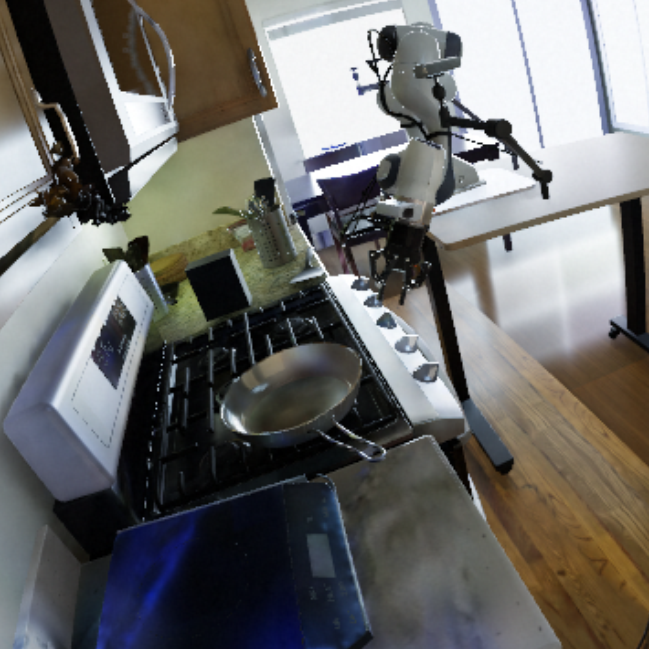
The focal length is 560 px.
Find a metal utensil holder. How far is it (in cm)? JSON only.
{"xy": [256, 233], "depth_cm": 169.5}
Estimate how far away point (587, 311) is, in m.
2.808
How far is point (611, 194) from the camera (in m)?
1.440
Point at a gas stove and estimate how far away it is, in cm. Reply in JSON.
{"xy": [280, 346], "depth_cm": 125.2}
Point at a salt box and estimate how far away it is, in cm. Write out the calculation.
Position in the image: (223, 286)
Opposite edges: (206, 255), (230, 314)
Apparent span = √((230 - 206)² + (314 - 255)²) = 64 px
Actual span ≈ 17.8 cm
Distance from the camera = focal length · actual span / apparent span = 560 · 17.8 / 64 = 155.8 cm
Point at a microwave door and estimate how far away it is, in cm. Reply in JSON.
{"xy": [123, 128], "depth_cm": 55.7}
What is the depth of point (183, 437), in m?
1.112
